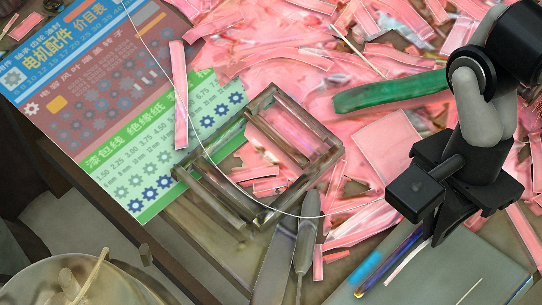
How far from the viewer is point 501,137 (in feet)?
4.561

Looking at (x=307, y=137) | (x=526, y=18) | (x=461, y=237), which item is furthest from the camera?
(x=307, y=137)

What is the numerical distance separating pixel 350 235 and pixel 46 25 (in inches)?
18.19

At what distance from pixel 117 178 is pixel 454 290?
396 mm

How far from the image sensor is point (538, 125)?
1.599m

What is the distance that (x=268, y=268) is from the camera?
5.131 feet

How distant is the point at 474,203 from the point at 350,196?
0.651ft

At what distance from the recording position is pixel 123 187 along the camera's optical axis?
1.635 metres

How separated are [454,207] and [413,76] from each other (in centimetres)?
25.5

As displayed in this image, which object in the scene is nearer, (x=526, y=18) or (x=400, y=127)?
(x=526, y=18)

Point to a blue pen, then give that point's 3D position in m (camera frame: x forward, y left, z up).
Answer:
(418, 231), at (1.536, -0.153, -0.082)

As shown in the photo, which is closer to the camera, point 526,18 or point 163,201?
point 526,18

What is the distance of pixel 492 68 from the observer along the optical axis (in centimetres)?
135.5

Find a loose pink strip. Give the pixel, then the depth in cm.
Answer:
(181, 79), 168.9 cm

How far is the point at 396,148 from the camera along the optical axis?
1602mm

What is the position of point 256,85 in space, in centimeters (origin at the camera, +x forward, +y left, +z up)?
(167.8, 1.7, 7.6)

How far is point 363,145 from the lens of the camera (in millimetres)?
1608

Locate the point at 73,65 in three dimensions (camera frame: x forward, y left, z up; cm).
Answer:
(172.1, 22.9, 10.1)

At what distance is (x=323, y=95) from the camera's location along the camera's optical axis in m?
1.661

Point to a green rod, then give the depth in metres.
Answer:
(417, 81), 1.627 metres
